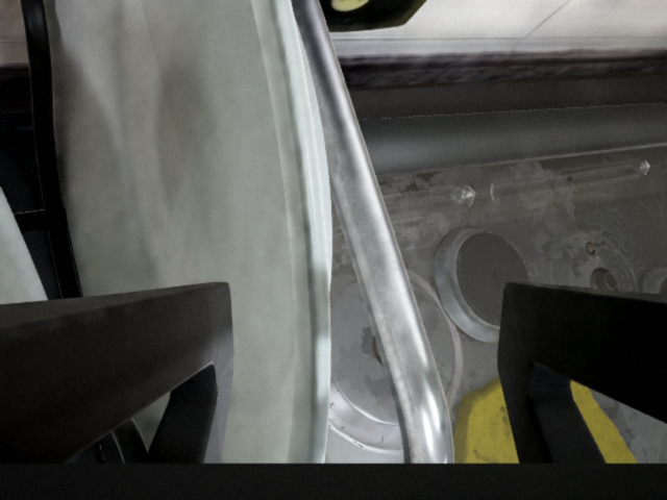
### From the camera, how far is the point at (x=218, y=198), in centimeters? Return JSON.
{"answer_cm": 18.6}

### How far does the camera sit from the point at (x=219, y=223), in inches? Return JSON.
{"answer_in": 7.4}

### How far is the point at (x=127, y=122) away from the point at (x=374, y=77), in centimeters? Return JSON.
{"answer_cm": 33.1}

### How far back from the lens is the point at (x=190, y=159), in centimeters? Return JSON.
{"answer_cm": 20.1}

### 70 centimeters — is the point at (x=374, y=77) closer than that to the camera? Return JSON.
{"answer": true}

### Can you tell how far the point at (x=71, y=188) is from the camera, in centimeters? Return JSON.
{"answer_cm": 29.0}

